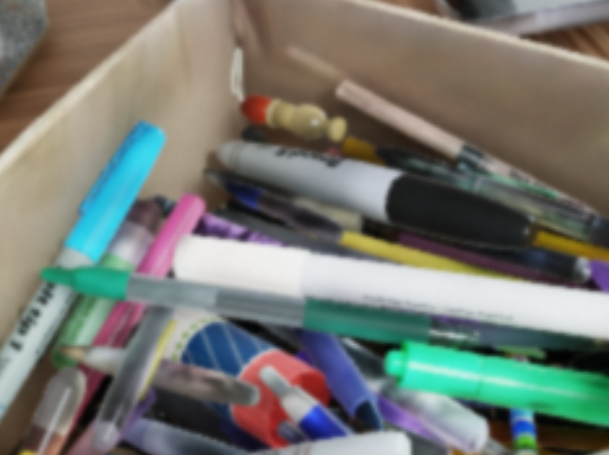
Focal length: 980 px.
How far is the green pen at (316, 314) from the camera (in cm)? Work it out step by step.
Actual size ≈ 14.1 cm
Edges: (41, 272), (478, 340)
Size in the image = sqrt((478 - 41)^2 + (340 - 272)^2) = 442 px
Depth = focal length * actual size / size in the image = 980 * 14.1 / 442 = 31.3 cm
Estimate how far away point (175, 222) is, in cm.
33.8
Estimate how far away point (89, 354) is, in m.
0.304
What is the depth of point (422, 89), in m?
0.355
